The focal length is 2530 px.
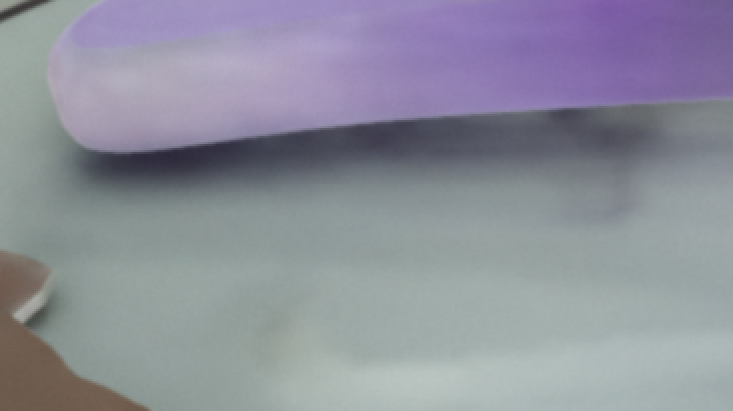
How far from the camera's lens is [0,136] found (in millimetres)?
302

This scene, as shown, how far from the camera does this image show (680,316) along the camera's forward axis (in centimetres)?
24.7

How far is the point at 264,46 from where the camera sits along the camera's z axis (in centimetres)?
27.5

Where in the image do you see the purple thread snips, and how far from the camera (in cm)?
(680, 36), 26.0 cm

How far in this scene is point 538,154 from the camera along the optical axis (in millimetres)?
278

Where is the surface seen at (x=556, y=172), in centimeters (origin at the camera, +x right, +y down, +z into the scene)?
(2.1, -0.4, 27.4)

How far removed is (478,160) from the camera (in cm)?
27.9

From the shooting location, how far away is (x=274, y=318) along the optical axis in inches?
10.13

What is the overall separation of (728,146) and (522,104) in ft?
0.075

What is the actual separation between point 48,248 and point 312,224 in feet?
0.096

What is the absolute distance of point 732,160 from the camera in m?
0.271

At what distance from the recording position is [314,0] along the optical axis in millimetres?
280

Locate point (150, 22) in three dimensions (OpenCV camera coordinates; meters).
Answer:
(-0.024, -0.021, 0.285)

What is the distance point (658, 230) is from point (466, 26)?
0.098 feet
